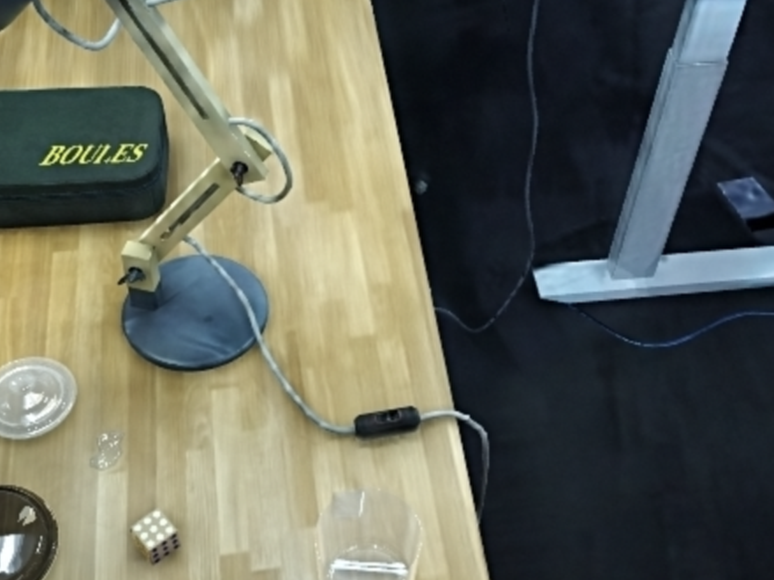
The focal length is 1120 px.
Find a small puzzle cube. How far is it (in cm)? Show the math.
Pixel: (159, 531)
Edge pixels: (142, 518), (168, 553)
Size in pixels = sqrt((168 - 142)^2 + (553 - 518)^2) = 44 px
True size: about 3.9 cm
Depth = focal length * true size / size in pixels = 1120 * 3.9 / 44 = 99.3 cm
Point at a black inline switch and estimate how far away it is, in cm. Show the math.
Pixel: (401, 422)
Edge pixels: (355, 428), (420, 418)
Size in pixels = sqrt((420 - 355)^2 + (428 - 418)^2) = 66 px
True size: about 6.3 cm
Depth = focal length * true size / size in pixels = 1120 * 6.3 / 66 = 106.9 cm
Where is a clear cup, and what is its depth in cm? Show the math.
Pixel: (361, 538)
Edge pixels: (314, 539), (422, 539)
Size in pixels = 422 - 314 = 108 px
True size: about 9.0 cm
Depth = focal length * true size / size in pixels = 1120 * 9.0 / 108 = 93.3 cm
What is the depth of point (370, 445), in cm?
107.4
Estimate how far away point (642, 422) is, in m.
1.982
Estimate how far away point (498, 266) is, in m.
2.208
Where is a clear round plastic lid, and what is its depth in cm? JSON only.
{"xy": [29, 403], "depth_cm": 106.3}
